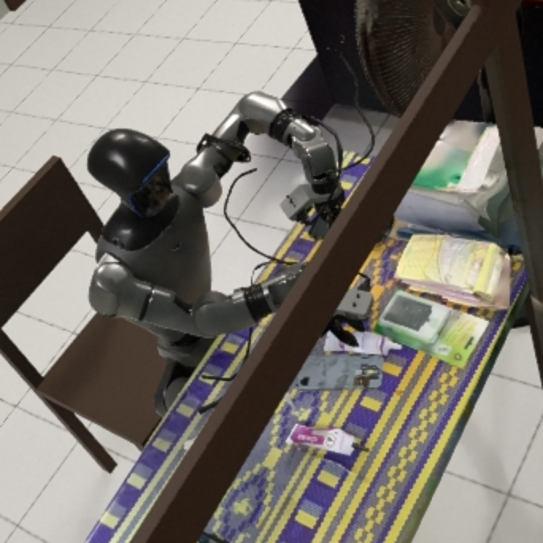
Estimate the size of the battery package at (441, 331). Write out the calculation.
True size ≈ 18.7 cm
Opposite edges: (386, 308), (476, 345)
Size in the image = √((476 − 386)² + (345 − 308)²) = 97 px
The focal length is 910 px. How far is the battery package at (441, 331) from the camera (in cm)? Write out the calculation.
Depth = focal length × true size ÷ size in the image = 910 × 18.7 ÷ 97 = 175.4 cm
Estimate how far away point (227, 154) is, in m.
1.716
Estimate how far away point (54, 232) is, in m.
2.285
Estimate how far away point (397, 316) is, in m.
1.697
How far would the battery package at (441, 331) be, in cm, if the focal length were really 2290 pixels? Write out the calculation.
Depth = focal length × true size ÷ size in the image = 2290 × 18.7 ÷ 97 = 441.5 cm
